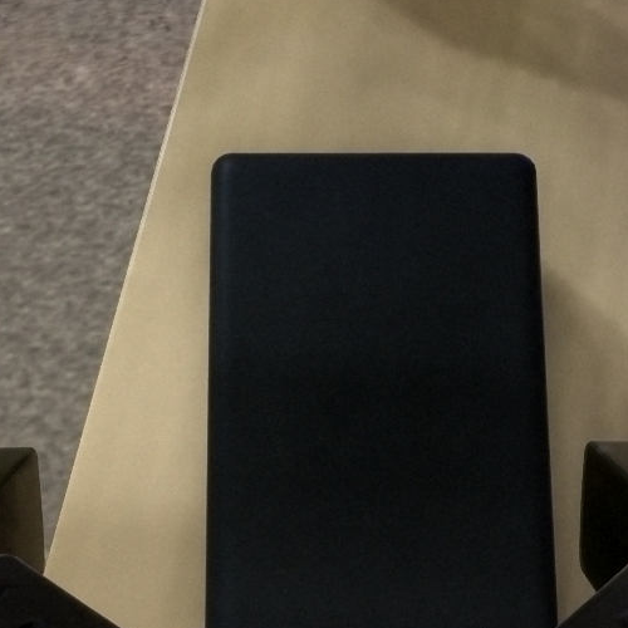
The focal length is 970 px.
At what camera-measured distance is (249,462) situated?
206 millimetres

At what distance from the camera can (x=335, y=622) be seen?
20.0 cm

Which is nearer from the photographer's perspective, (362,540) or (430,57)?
(362,540)

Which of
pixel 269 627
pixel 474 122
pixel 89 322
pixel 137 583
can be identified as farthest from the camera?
pixel 89 322

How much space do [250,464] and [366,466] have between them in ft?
0.08

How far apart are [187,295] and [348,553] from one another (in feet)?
0.29

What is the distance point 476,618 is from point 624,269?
0.11 m

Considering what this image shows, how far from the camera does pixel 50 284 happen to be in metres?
1.01

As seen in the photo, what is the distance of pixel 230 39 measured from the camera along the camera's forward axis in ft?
0.90

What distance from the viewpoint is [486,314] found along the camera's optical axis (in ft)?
0.70

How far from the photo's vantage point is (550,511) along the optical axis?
20.8 cm

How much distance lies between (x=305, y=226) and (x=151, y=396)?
0.07 m

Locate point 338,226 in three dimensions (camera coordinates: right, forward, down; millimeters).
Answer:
(5, 216, -19)

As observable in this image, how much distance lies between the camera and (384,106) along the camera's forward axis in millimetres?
273

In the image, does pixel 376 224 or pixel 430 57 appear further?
pixel 430 57

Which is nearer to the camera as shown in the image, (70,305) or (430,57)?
(430,57)

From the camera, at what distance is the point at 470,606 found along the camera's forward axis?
20.2cm

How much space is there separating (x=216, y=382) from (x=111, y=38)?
931 millimetres

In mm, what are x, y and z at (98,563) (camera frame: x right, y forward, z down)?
(-55, 246, 64)

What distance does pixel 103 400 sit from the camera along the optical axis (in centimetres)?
25.4

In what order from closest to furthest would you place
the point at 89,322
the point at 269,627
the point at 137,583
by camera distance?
the point at 269,627, the point at 137,583, the point at 89,322

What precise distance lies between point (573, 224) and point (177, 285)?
0.360 feet

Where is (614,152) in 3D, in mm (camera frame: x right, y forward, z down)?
(84, 273, -45)
